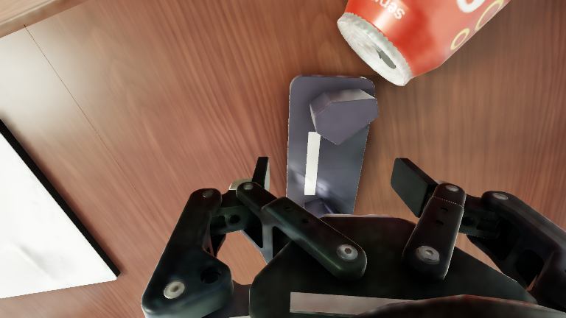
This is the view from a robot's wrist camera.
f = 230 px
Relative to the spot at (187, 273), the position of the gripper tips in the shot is higher.
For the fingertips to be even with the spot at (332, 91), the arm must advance 1.3 cm.
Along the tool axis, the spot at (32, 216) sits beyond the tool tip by 2.2 cm.
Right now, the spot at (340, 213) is 6.3 cm from the gripper tips.
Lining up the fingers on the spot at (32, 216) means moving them 27.8 cm to the left and 7.3 cm down.
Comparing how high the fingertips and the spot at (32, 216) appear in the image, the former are higher.
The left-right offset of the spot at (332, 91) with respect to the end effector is 0.2 cm to the right.
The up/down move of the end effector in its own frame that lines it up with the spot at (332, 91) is 4.8 cm up.
